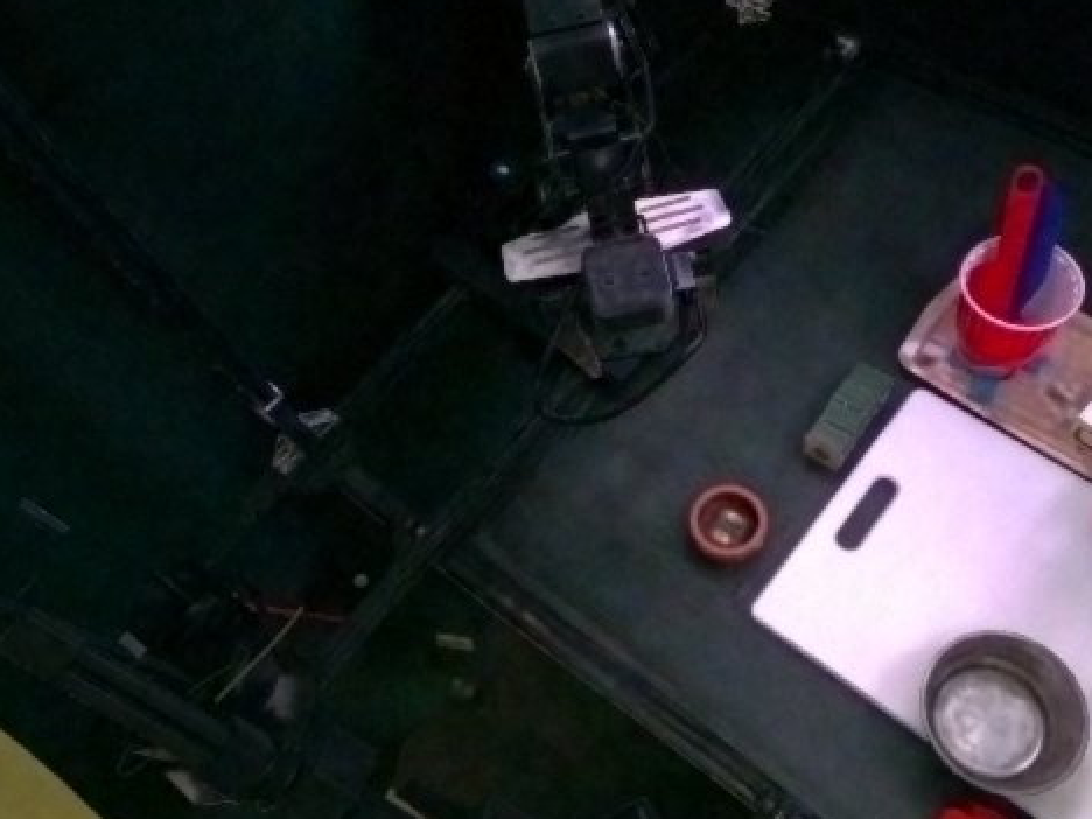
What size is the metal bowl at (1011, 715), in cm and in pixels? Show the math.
Physical span ≈ 12.2 cm
Edge pixels: (919, 712), (1089, 712)
Span in pixels = 1089 - 919 = 170 px
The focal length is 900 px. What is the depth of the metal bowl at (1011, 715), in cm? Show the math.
Distance from the camera = focal length · physical span / span in pixels = 900 · 12.2 / 170 = 64.6 cm
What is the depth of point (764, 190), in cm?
98.5
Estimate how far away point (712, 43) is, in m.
1.08
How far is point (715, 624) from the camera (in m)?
0.78
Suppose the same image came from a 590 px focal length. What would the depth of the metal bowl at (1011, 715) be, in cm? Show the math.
Distance from the camera = focal length · physical span / span in pixels = 590 · 12.2 / 170 = 42.3 cm
